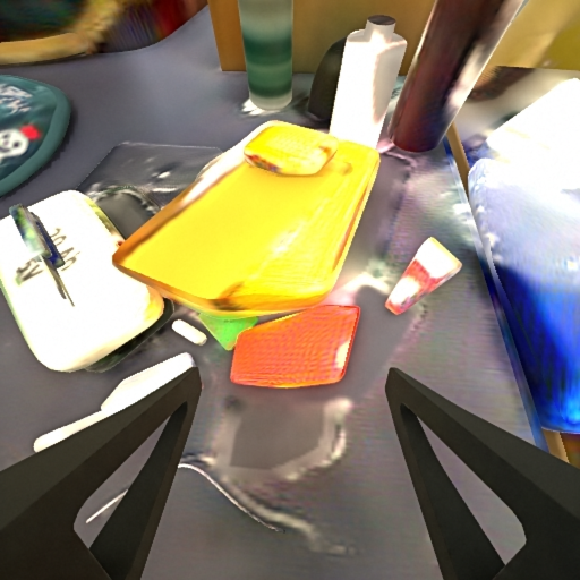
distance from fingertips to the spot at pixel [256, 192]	14.1 centimetres
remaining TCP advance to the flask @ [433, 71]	18.2 centimetres
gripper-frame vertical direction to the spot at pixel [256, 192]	up
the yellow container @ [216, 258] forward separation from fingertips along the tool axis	6.5 centimetres
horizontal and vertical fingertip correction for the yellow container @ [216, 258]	5.1 centimetres left; 3.9 centimetres up
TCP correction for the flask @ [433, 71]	12.3 centimetres right; 17.6 centimetres up
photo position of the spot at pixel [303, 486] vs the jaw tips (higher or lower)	lower
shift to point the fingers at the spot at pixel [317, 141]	1.9 centimetres right; 11.7 centimetres up
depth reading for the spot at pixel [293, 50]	31.8 centimetres
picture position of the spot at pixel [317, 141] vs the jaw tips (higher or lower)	higher
